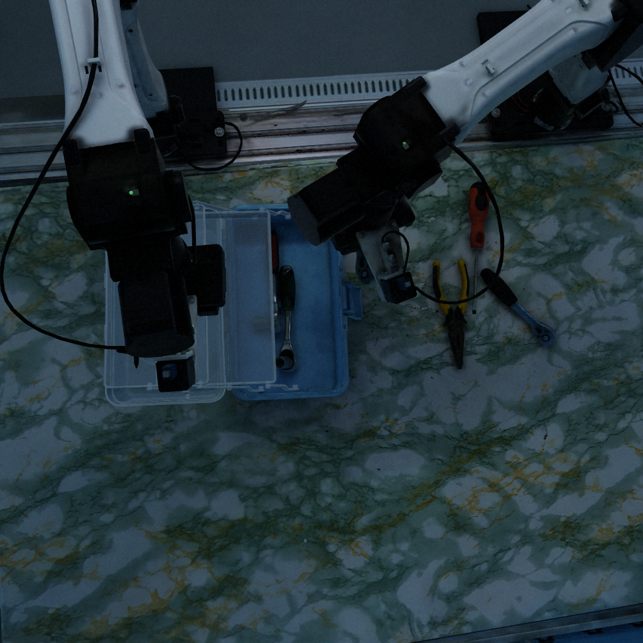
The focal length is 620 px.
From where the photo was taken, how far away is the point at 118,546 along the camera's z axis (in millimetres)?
836

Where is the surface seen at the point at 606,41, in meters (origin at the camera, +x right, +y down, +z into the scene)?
(0.275, -0.270, 0.596)

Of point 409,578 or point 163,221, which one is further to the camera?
point 409,578

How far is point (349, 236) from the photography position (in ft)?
2.342

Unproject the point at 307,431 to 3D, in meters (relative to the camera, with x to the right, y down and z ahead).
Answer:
(-0.020, 0.156, 0.882)

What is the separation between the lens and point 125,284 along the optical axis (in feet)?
1.610

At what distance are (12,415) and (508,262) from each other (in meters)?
0.752

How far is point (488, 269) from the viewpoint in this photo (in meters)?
0.928

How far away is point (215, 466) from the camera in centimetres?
86.3

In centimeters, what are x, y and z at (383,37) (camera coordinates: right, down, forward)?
(10.0, -45.2, 98.5)

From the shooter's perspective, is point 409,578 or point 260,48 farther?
point 260,48

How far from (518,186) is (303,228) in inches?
18.87

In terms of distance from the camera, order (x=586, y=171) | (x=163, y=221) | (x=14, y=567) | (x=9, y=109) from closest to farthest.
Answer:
(x=163, y=221)
(x=14, y=567)
(x=9, y=109)
(x=586, y=171)

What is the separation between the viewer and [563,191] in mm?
974

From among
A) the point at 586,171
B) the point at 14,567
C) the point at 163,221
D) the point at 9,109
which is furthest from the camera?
the point at 586,171

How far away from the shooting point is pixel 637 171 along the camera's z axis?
0.991 metres

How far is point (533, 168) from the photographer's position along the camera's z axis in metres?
0.975

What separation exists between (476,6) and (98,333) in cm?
79.0

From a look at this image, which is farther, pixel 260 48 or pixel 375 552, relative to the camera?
pixel 260 48

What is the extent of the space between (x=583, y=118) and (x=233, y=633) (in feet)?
3.034

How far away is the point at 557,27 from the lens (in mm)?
535

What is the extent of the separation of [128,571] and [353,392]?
0.390 meters

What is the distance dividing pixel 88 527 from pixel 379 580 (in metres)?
0.405
